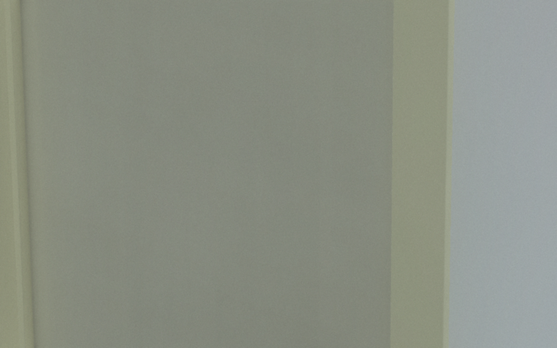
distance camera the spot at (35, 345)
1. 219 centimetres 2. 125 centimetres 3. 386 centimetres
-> 3. 386 centimetres
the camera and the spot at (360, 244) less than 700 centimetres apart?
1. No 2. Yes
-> 2. Yes
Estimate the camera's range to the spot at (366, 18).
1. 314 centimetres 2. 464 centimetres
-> 1. 314 centimetres
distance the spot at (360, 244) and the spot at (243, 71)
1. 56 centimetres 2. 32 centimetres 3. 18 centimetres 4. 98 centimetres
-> 2. 32 centimetres
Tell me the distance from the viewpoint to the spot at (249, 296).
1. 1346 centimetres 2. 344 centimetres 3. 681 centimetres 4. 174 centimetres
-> 2. 344 centimetres
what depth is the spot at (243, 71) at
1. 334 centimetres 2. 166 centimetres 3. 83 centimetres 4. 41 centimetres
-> 1. 334 centimetres
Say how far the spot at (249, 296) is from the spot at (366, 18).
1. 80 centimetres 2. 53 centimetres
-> 2. 53 centimetres
